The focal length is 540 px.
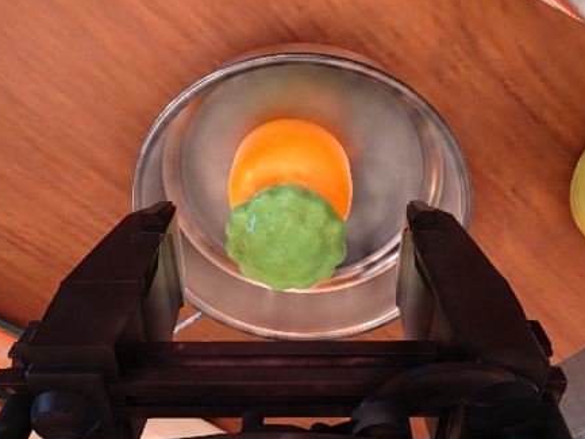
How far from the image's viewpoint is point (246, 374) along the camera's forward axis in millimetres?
94

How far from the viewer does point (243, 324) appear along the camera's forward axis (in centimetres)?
18.1

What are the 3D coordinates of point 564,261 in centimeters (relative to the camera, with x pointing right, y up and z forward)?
(10.2, -1.6, 19.8)

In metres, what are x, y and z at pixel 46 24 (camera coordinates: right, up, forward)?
(-0.071, 0.056, 0.158)

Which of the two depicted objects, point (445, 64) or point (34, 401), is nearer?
point (34, 401)

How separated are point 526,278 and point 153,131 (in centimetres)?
14.7

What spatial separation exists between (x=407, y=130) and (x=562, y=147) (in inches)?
2.06

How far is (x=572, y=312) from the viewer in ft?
0.69

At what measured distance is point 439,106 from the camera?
16.7cm

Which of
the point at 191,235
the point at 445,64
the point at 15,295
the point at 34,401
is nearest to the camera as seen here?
the point at 34,401

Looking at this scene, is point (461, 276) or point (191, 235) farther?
point (191, 235)

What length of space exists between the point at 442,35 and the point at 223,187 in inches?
3.32

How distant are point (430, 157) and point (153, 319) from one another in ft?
0.35

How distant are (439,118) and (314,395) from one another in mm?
81

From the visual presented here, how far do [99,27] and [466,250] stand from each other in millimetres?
121

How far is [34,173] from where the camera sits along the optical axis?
184 mm

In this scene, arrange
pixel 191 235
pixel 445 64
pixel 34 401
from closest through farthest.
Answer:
pixel 34 401 < pixel 445 64 < pixel 191 235

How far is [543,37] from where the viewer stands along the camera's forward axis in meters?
0.15

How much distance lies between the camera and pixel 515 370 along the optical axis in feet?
0.27

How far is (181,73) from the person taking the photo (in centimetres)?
16.4

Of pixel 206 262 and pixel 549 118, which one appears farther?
pixel 206 262

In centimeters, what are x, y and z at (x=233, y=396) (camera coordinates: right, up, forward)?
(-1.1, -3.2, 9.8)

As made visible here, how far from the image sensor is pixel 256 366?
0.324 ft
